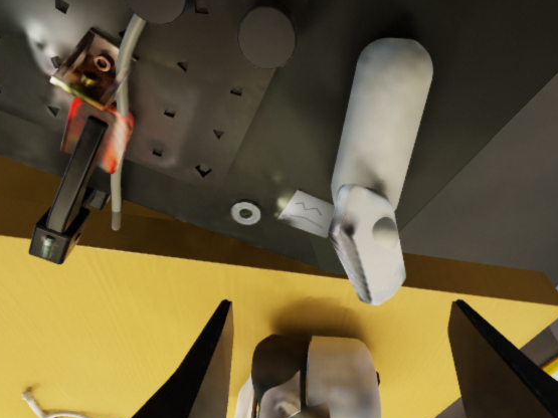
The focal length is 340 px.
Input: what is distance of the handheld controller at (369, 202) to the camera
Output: 0.151 meters
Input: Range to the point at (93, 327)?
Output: 0.324 meters
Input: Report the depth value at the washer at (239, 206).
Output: 0.216 meters
